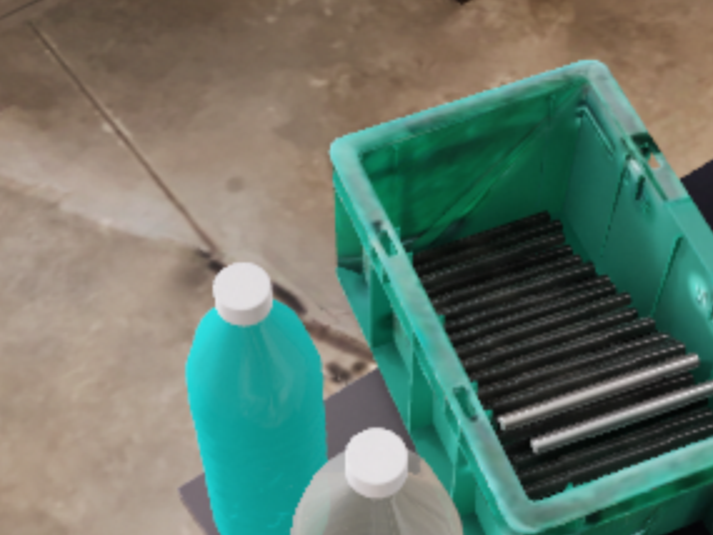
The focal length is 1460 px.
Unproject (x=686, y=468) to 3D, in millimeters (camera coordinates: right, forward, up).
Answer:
(195, 864, -119)

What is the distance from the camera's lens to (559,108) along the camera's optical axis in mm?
1044

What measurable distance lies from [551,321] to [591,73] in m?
0.177

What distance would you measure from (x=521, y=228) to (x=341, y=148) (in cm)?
19.0

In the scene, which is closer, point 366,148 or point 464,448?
point 464,448

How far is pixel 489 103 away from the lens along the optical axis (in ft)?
3.341

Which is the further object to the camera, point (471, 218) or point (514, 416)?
point (471, 218)

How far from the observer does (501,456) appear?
2.853ft

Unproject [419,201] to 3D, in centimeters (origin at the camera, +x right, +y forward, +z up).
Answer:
(4.6, 106.7, 4.8)

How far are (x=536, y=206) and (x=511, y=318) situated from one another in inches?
5.65

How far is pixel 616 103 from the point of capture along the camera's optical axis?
3.337 ft

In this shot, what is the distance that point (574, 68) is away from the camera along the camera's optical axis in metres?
1.035

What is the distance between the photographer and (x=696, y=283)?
96.2 cm

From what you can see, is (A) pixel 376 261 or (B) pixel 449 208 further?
(B) pixel 449 208

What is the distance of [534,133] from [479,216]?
8.7 centimetres

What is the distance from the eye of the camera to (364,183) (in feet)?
3.221

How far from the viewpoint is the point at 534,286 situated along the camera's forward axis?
1044mm
